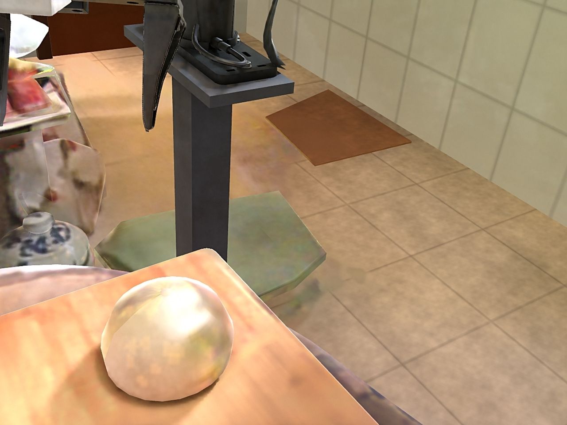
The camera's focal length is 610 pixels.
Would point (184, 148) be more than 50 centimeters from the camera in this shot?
Yes
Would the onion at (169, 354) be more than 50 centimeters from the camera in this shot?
No
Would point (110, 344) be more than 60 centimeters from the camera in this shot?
No
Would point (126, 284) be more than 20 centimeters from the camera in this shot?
Yes
